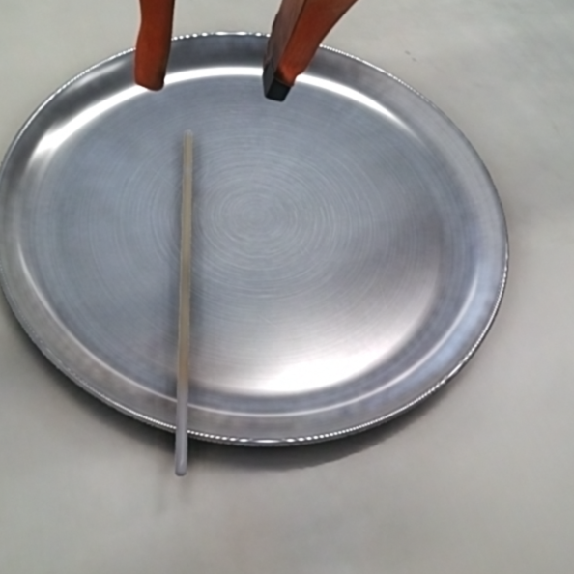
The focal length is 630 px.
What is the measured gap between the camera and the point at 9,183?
31.1cm

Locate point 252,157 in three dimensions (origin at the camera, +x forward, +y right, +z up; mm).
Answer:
(357, -19, 73)

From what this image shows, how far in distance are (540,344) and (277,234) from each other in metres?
0.144

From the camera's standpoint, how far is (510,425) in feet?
0.947

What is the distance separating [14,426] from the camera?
259 mm

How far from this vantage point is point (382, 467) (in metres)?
0.270

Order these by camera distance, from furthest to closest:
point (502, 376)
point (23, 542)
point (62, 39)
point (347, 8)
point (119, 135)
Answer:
point (62, 39) → point (119, 135) → point (502, 376) → point (23, 542) → point (347, 8)

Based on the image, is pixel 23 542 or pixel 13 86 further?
pixel 13 86

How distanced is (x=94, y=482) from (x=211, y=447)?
0.050 meters

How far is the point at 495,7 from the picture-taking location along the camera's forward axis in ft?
1.520

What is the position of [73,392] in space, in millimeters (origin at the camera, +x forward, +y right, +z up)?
(270, -94, -47)

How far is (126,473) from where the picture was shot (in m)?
0.255

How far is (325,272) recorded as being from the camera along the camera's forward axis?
32.1cm

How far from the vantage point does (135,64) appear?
8.08 inches

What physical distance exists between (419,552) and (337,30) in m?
0.330

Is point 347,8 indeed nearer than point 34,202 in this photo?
Yes

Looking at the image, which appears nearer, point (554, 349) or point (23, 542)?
point (23, 542)

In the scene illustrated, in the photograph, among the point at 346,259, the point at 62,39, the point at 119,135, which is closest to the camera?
the point at 346,259

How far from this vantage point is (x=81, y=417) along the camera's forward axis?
10.43 inches

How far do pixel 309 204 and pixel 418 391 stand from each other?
122 millimetres

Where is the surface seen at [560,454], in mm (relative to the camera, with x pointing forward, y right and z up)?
(284, 125, -76)

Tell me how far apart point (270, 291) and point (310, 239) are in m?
0.040

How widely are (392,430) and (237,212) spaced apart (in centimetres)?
13.9
